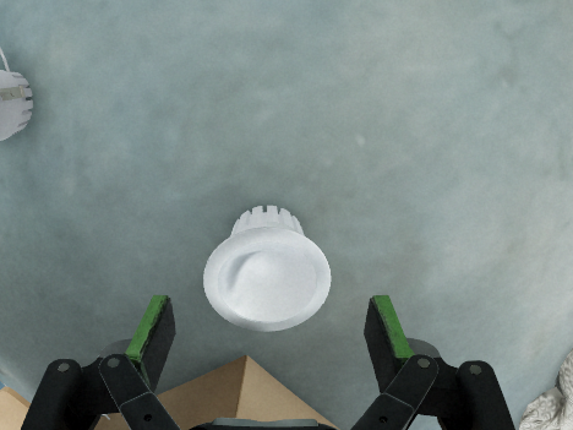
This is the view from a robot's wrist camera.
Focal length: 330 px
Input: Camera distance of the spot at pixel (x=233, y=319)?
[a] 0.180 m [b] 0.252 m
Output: a
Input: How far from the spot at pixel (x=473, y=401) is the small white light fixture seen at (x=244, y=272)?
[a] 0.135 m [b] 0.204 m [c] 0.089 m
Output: a
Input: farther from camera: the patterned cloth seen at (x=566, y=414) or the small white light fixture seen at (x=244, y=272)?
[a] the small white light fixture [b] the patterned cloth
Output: b
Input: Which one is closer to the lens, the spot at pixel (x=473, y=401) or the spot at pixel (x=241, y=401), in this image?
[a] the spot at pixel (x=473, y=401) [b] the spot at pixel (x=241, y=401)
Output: a
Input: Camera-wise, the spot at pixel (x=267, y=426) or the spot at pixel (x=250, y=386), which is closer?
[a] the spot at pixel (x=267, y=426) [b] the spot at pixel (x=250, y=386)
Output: a
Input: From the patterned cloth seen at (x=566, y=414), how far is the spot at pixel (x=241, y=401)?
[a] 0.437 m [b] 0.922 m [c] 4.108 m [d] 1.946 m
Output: a
